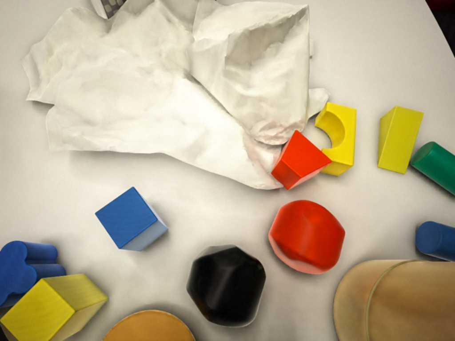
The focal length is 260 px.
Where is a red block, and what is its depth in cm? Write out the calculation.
Pixel: (313, 252)
Edge pixels: (273, 222), (341, 251)
Size in the image = √((341 − 273)² + (251 − 222)²) = 74 px
Real size ≈ 5.5 cm
Depth = focal length × real size ÷ size in the image = 260 × 5.5 ÷ 74 = 19.3 cm
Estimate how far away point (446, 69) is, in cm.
32.2
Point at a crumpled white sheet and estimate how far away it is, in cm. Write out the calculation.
Pixel: (265, 98)
Edge pixels: (256, 139), (260, 1)
Size in the image = √((260 − 256)² + (139 − 1)²) = 138 px
Real size ≈ 13.1 cm
Depth = focal length × real size ÷ size in the image = 260 × 13.1 ÷ 138 = 24.7 cm
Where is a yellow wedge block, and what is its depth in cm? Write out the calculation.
Pixel: (392, 132)
Edge pixels: (387, 169), (404, 107)
Size in the image = √((404 − 387)² + (169 − 107)²) = 64 px
Real size ≈ 6.4 cm
Depth = focal length × real size ÷ size in the image = 260 × 6.4 ÷ 64 = 26.0 cm
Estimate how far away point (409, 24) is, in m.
0.342
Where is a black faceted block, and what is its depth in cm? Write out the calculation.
Pixel: (232, 300)
Edge pixels: (188, 275), (262, 294)
Size in the image = √((262 − 188)² + (294 − 275)²) = 76 px
Real size ≈ 5.3 cm
Depth = focal length × real size ÷ size in the image = 260 × 5.3 ÷ 76 = 18.1 cm
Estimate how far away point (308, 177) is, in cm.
23.8
